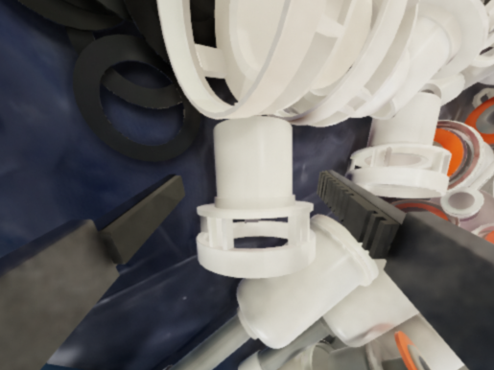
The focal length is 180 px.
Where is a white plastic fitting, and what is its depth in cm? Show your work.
Position in the image: (255, 139)
Edges: (256, 115), (256, 277)
Apparent size = 277 - 115 = 162 px
Real size ~ 8.5 cm
Depth = focal length * real size / apparent size = 180 * 8.5 / 162 = 9.4 cm
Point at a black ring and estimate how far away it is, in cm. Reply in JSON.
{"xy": [136, 47], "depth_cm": 9.8}
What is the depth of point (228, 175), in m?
0.105
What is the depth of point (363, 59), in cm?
7.4
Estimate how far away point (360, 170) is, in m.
0.172
